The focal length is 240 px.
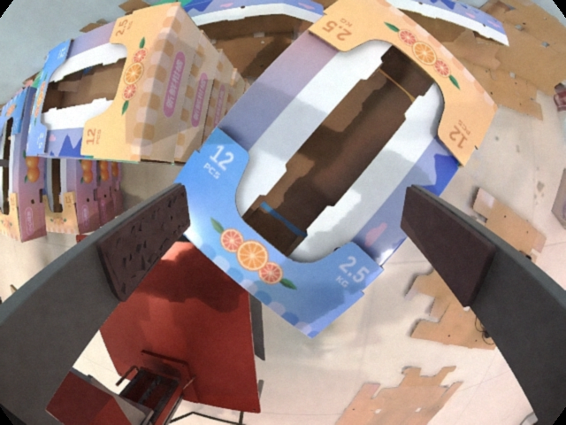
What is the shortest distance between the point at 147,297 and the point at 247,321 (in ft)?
0.903

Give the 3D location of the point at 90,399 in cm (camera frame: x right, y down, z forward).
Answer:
(-26.3, 25.6, 17.1)

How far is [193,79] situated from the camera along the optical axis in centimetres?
34.5

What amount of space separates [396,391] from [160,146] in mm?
1235

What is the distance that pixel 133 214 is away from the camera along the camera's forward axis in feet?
0.209

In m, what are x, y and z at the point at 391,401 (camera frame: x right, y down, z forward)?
(0.511, 0.891, 0.782)

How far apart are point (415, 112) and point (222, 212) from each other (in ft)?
0.813

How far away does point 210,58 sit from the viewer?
0.375 meters

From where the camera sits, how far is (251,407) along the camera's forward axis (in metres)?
0.545

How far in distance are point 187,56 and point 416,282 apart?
0.883 m

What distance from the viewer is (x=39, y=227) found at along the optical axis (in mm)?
389

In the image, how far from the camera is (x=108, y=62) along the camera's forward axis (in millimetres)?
250

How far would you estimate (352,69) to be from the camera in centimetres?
22.5

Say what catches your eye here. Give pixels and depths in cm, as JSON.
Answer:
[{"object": "flat cardboard sheet", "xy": [402, 405], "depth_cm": 78.2}, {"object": "stack box", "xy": [348, 186], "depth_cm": 32.8}]

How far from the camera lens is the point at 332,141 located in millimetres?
322

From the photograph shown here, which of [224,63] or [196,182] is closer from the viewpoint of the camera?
[196,182]

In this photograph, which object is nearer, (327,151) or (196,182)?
(196,182)

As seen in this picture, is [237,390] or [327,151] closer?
[327,151]
